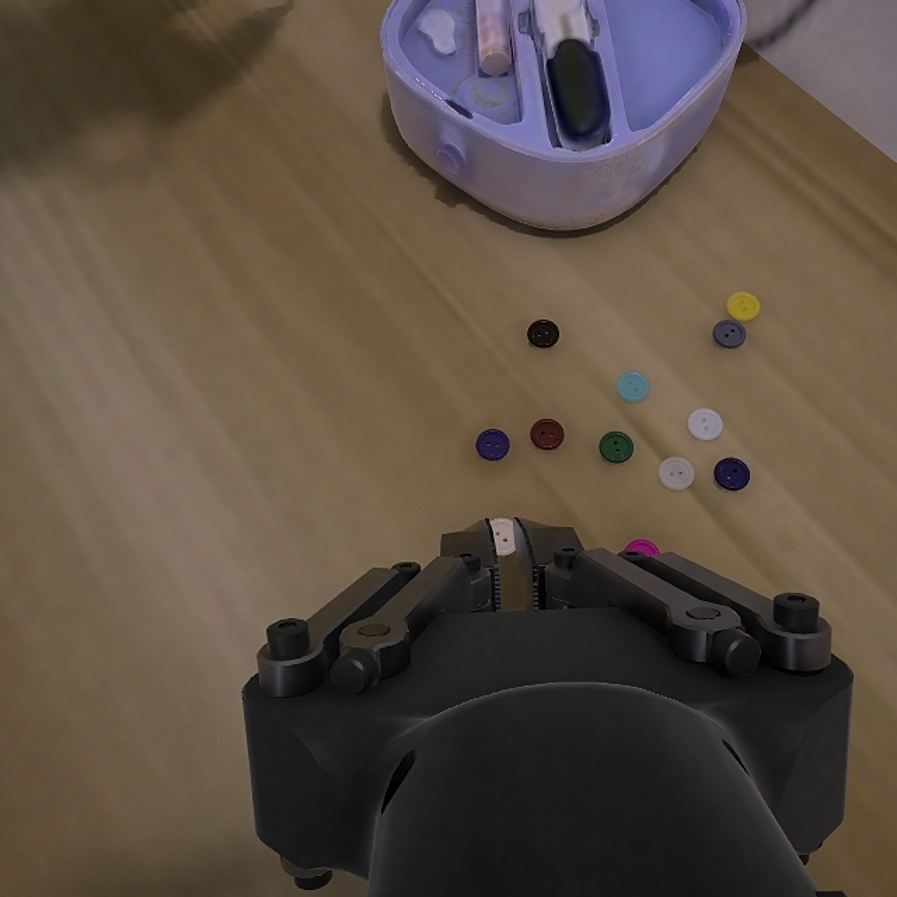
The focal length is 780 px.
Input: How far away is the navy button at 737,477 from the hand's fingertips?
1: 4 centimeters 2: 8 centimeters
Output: 2
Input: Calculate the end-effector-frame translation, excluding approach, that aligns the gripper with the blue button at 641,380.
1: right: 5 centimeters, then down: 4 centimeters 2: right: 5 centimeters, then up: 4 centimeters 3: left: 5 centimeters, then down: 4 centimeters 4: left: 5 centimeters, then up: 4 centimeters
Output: 2
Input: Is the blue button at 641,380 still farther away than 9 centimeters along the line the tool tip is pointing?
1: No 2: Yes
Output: 1
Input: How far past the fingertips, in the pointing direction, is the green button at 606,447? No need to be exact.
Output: 3 centimeters
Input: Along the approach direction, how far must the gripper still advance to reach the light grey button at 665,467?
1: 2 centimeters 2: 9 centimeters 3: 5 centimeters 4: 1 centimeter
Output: 1
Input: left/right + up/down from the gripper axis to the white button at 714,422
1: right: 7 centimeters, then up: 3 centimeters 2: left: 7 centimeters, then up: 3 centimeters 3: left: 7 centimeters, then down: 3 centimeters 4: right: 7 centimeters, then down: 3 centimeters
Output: 1
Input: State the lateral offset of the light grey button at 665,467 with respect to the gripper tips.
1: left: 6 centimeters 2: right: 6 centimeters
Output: 2
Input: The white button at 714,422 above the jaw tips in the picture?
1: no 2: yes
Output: 2
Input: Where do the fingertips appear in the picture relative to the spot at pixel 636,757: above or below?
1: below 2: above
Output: 2
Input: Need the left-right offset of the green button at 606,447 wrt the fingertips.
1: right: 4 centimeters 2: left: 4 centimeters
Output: 1
